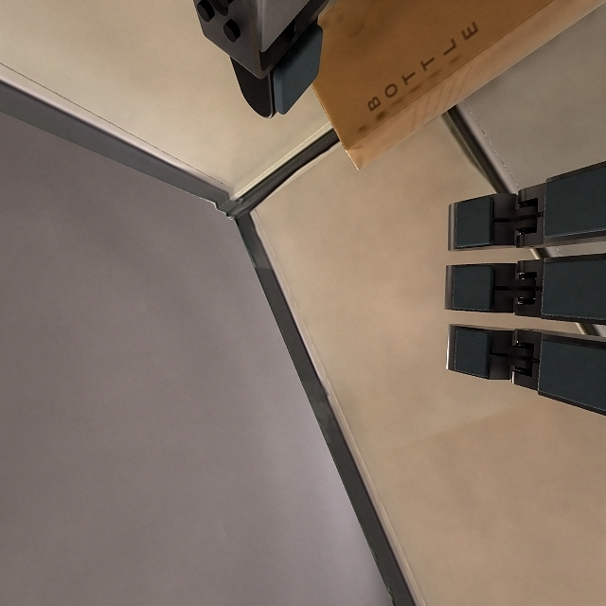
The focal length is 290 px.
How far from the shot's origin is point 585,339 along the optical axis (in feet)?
0.363

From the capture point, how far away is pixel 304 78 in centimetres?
9.7

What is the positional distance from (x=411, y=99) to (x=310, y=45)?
8.2cm

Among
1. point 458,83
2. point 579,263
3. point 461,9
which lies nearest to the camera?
point 579,263

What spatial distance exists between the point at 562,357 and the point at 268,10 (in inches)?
5.89

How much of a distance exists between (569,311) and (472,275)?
4.2 cm

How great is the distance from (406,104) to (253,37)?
10.6 cm

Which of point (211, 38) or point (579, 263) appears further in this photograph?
point (579, 263)

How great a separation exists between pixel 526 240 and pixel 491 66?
0.104 m

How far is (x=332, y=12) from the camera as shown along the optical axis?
5.81 inches

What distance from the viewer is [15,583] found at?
1187 millimetres

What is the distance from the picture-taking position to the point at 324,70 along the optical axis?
0.155 meters

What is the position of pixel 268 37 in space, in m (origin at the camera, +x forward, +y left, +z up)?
(0.075, 0.009, 0.068)

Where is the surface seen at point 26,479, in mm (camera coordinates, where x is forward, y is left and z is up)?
(1341, 1269, -809)

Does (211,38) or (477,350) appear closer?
(211,38)

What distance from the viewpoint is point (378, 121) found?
0.153 meters

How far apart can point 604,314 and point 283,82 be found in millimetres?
136

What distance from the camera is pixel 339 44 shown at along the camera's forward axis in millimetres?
150

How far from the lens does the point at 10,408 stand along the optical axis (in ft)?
4.601

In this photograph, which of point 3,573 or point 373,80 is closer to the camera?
point 373,80

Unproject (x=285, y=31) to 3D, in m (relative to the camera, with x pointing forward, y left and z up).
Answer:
(0.083, 0.005, 0.077)

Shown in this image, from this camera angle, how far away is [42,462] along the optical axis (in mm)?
1411

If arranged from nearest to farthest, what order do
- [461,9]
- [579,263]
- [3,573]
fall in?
[579,263] < [461,9] < [3,573]
